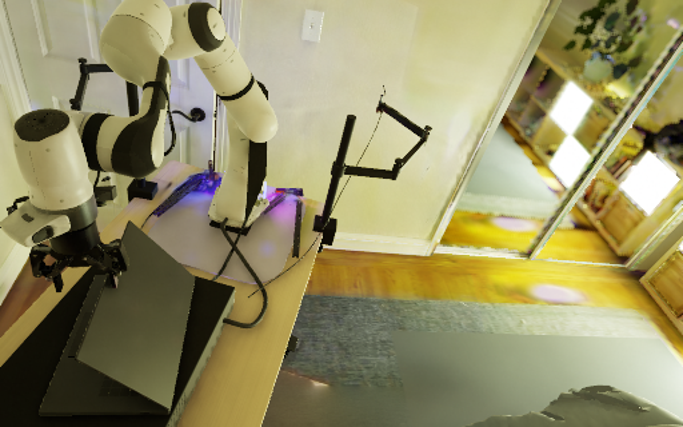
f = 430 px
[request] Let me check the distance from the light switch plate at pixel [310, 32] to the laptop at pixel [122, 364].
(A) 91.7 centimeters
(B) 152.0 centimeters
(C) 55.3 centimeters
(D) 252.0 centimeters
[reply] (B)
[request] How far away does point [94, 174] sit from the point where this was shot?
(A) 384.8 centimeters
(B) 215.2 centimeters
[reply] (B)
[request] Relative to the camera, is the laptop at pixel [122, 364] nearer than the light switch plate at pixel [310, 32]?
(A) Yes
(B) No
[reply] (A)
